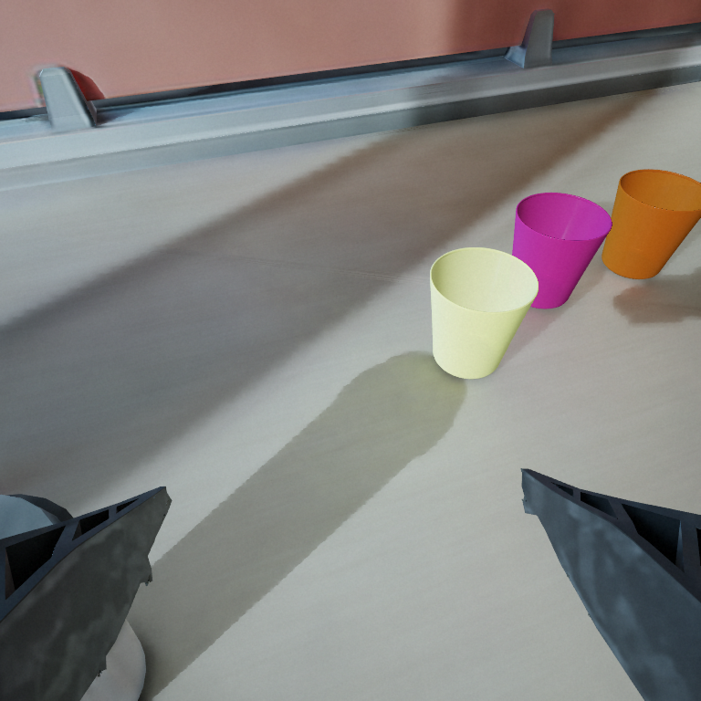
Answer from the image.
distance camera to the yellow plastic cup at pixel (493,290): 0.404 metres
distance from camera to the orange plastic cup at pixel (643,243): 0.454 metres
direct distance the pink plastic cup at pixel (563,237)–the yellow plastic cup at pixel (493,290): 0.116 metres
